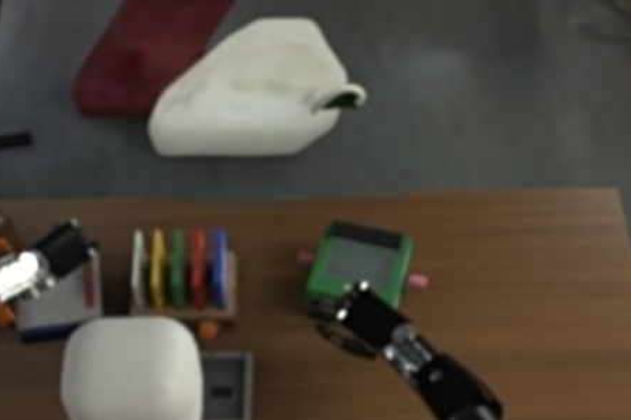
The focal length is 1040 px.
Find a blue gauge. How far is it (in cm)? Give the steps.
Position in the image: (222, 299)
Opposite edges: (220, 228), (220, 310)
Apparent span = 310 − 228 = 82 px
Actual span ≈ 13.8 cm
Distance = focal length × actual span / apparent span = 1040 × 13.8 / 82 = 175.0 cm
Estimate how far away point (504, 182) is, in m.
2.902
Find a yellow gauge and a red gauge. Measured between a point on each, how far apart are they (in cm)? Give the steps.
Yellow gauge: at (158, 252), depth ≈ 174.5 cm
Red gauge: at (198, 257), depth ≈ 173.2 cm
Offset in the image plane ≈ 6.8 cm
Depth offset = 174.5 − 173.2 = 1.3 cm
Distance = √(offset in the image plane² + depth offset²) = √(6.8² + 1.3²) = 6.9 cm
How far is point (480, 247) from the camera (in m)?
1.868
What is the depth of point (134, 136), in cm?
304.6
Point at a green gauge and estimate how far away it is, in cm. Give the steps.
Position in the image: (178, 252)
Opposite edges: (178, 230), (178, 311)
Apparent span = 311 − 230 = 81 px
Actual span ≈ 13.8 cm
Distance = focal length × actual span / apparent span = 1040 × 13.8 / 81 = 177.2 cm
